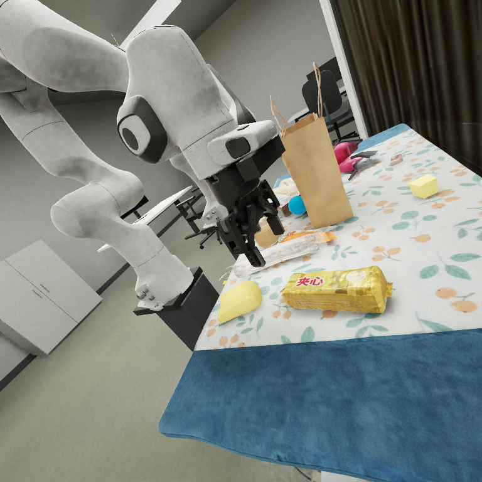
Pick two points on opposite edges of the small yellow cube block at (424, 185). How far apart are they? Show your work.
True span ≈ 4.6 cm
Edge pixels: (420, 177), (429, 195)
Span in pixels = √((429 − 420)² + (195 − 177)²) = 20 px
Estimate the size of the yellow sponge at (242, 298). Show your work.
True span ≈ 10.0 cm
Edge pixels: (219, 310), (260, 290)
Span in pixels = √((260 − 219)² + (310 − 290)²) = 46 px
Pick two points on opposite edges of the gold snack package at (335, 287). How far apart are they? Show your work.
True span ≈ 6.6 cm
Edge pixels: (334, 310), (336, 270)
Span in pixels = √((336 − 334)² + (310 − 270)²) = 40 px
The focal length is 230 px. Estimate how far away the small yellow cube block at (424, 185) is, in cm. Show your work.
Distance = focal length × true span / span in pixels = 230 × 4.6 / 20 = 52.9 cm
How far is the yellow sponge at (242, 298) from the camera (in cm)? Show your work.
Distance = focal length × true span / span in pixels = 230 × 10.0 / 46 = 50.0 cm
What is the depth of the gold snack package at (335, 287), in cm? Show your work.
Distance = focal length × true span / span in pixels = 230 × 6.6 / 40 = 38.0 cm
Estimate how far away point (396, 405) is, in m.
0.252
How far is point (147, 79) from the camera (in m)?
0.276
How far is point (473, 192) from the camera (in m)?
0.450
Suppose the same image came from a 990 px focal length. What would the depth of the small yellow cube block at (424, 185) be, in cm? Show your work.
Distance = focal length × true span / span in pixels = 990 × 4.6 / 20 = 227.7 cm
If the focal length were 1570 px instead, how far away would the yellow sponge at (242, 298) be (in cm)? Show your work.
Distance = focal length × true span / span in pixels = 1570 × 10.0 / 46 = 341.3 cm
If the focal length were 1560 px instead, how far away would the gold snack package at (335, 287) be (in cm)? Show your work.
Distance = focal length × true span / span in pixels = 1560 × 6.6 / 40 = 257.4 cm
